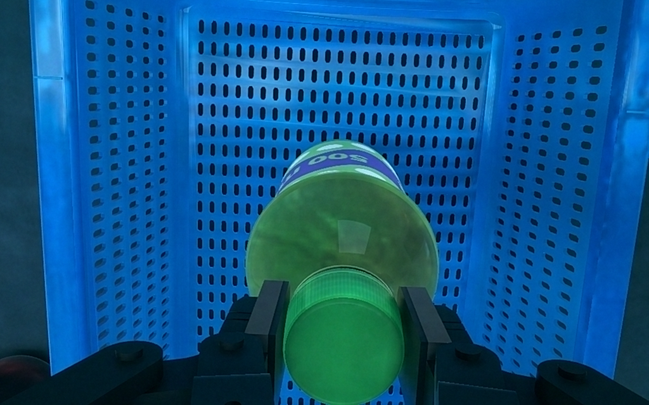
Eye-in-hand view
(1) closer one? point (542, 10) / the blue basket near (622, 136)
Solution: The blue basket near (622, 136)
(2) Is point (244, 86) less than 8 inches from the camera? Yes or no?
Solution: No
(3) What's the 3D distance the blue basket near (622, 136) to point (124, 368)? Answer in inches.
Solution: Roughly 9.1 inches
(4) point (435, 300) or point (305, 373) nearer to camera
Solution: Point (305, 373)
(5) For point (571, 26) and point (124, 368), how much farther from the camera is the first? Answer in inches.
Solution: Roughly 7.1 inches
